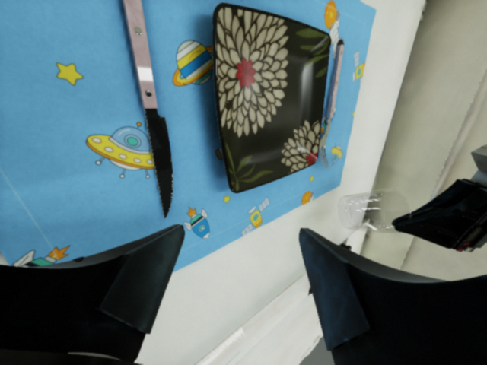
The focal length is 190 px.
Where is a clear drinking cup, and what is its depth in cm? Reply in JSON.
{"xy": [361, 211], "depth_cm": 32.9}
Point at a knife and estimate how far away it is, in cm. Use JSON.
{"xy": [160, 153], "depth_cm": 19.2}
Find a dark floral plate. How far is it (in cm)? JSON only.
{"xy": [256, 94], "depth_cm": 23.6}
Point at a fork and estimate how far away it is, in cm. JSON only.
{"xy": [334, 91], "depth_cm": 33.3}
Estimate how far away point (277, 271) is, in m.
0.433
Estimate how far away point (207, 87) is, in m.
0.205
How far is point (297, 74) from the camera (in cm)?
26.8
